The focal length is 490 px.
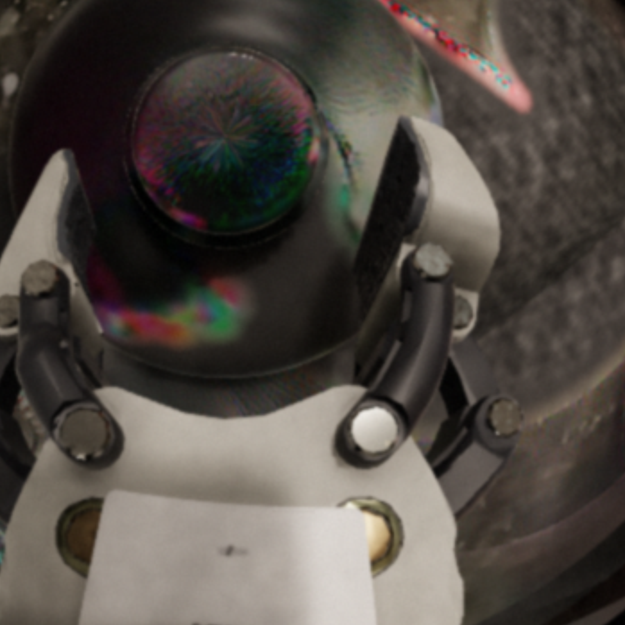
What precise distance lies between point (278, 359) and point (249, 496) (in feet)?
0.383

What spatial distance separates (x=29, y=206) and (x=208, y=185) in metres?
0.051

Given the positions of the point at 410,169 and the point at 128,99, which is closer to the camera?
the point at 410,169

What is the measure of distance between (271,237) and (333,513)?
10.2 cm

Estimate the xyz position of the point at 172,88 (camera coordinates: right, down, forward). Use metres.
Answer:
(-0.038, -0.062, 0.123)

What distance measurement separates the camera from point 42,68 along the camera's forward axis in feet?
0.469

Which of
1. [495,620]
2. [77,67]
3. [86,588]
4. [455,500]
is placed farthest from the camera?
[77,67]

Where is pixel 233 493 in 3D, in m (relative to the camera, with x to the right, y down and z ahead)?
(-0.011, 0.028, 0.071)

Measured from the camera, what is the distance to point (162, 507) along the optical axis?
2.67 inches

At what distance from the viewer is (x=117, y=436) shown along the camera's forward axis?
0.067 meters

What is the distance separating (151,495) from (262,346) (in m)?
0.113

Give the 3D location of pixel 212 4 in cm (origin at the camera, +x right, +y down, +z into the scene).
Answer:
(-3.1, -10.3, 13.9)

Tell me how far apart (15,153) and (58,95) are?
0.101ft

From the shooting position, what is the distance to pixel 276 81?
127 millimetres

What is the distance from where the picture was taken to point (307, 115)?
0.131 meters

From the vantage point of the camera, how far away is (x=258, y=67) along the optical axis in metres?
0.126

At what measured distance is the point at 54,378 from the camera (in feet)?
0.217

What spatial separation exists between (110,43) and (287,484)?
0.148m

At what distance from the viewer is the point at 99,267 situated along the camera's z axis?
0.158 metres

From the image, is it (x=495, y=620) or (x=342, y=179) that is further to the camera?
(x=342, y=179)

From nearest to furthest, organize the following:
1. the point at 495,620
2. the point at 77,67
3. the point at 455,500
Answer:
1. the point at 495,620
2. the point at 455,500
3. the point at 77,67

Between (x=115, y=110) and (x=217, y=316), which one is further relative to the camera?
(x=217, y=316)

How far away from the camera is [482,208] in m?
0.090
